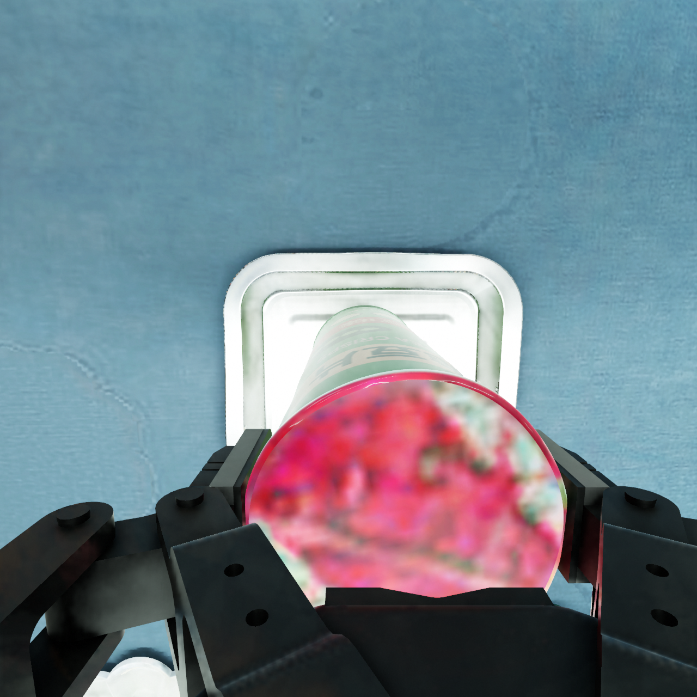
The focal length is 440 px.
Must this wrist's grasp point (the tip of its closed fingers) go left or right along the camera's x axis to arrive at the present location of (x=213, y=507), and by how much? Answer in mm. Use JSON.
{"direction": "left", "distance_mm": 37}

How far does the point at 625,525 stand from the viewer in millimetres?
75

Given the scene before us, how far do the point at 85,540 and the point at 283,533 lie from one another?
1.53 inches

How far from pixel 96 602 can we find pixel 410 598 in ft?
0.176

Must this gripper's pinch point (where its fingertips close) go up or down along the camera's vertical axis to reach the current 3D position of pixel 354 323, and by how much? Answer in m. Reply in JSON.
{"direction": "up", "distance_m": 0.044}

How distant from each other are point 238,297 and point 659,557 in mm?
249

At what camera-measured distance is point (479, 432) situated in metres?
0.092

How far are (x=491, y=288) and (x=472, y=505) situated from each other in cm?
20.4

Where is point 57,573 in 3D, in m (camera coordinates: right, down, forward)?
(-0.042, 0.033, 0.064)

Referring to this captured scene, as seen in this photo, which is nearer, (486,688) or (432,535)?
(486,688)

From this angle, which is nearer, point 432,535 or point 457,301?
point 432,535

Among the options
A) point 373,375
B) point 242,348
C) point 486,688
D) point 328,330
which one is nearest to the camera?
point 486,688

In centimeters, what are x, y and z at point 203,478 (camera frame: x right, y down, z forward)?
(-3.4, 3.0, 10.2)

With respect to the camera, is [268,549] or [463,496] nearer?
[268,549]

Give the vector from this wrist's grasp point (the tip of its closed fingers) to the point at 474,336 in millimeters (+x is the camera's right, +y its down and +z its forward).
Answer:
(71, -41, 165)

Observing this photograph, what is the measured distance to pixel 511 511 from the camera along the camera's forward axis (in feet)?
0.311

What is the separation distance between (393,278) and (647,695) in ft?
0.826

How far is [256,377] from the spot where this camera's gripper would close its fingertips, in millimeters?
180

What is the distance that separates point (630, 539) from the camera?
63 millimetres

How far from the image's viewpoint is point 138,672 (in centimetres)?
33.6

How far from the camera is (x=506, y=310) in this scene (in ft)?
0.902

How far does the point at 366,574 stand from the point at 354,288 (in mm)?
210

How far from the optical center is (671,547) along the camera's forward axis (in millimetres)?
61

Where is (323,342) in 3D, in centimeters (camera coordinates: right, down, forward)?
(-1.1, -0.2, 19.2)

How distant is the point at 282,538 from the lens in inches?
3.77

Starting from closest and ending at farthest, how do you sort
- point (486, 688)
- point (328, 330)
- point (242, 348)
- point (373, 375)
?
point (486, 688)
point (373, 375)
point (328, 330)
point (242, 348)

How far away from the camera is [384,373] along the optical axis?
0.091 m
